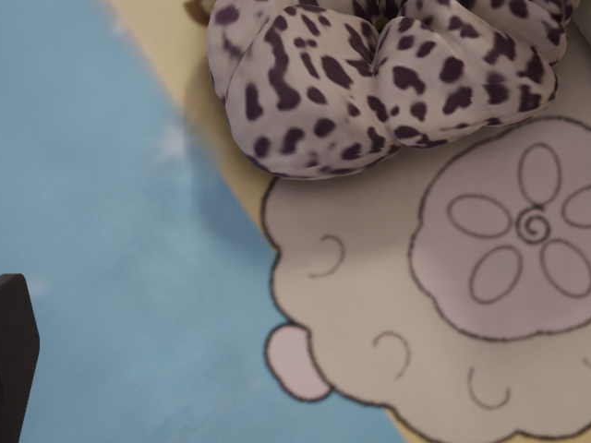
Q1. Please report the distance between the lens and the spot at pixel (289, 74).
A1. Looks like 6.5 inches.

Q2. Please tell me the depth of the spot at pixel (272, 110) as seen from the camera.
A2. The spot at pixel (272, 110) sits about 6.6 inches away.

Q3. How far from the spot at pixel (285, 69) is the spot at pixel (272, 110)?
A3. Straight line: 0.4 inches.

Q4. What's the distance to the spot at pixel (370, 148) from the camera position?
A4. That's 6.6 inches.

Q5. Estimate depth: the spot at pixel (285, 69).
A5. It's about 6.5 inches away.

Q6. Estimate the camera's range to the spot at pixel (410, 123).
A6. Looks like 6.5 inches.

